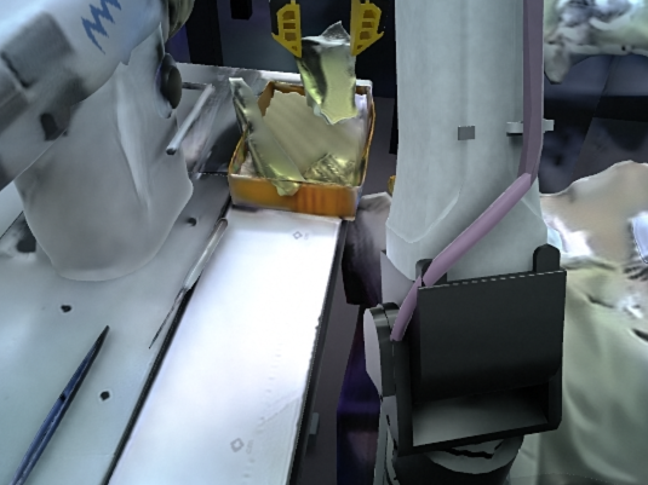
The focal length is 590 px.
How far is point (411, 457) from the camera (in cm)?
30.2
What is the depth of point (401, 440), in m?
0.274
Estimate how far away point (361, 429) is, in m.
0.661
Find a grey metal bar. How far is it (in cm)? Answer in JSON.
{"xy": [207, 90], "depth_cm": 52.3}
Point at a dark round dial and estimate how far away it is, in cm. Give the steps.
Pixel: (166, 87)
Edge pixels: (167, 53), (167, 118)
Size in the image = 118 - 53 = 65 px
Real size ≈ 5.2 cm
Distance from the camera = focal length * real size / size in the image = 590 * 5.2 / 65 = 47.2 cm
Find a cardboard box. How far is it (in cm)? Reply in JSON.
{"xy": [349, 197], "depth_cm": 52.8}
